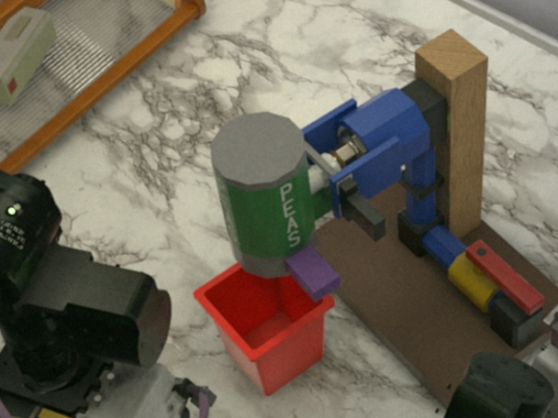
How far off is the tin at (253, 157) from whoever took this picture? Answer: Approximately 87.9 centimeters
Say whether the spot at (197, 346) sits closer to the lens than the pale green box at (20, 34) does. True or false? Answer: True
Please report the distance between the lens and the spot at (38, 5). Answer: Approximately 138.8 centimeters
checking depth order, the spot at (57, 379) or the spot at (477, 193) nearer the camera? Answer: The spot at (57, 379)
What's the distance to the spot at (218, 6) from the camera position? Answer: Approximately 139.0 centimeters
Need depth of the spot at (434, 346) from the camera. Answer: Approximately 105.2 centimeters
